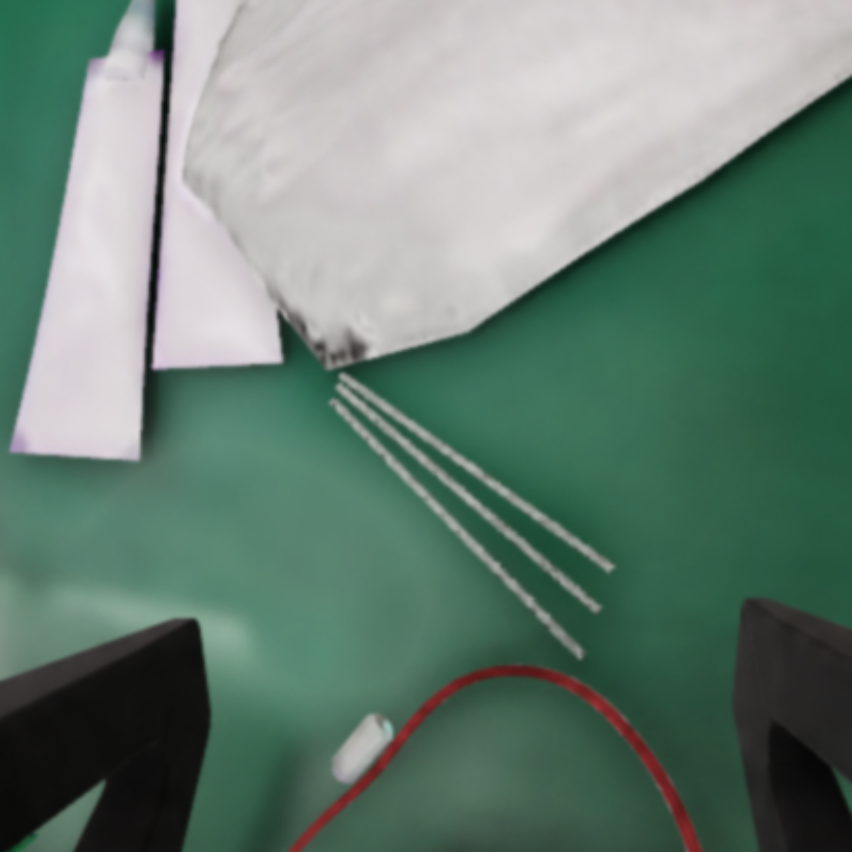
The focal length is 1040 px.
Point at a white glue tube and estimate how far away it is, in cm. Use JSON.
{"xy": [83, 344], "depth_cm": 27.3}
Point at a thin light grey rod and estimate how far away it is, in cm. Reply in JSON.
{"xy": [569, 584], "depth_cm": 23.9}
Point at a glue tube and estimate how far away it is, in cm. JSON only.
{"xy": [209, 290], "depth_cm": 26.6}
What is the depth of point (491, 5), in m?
0.24
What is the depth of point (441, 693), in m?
0.23
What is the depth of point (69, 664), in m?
0.09
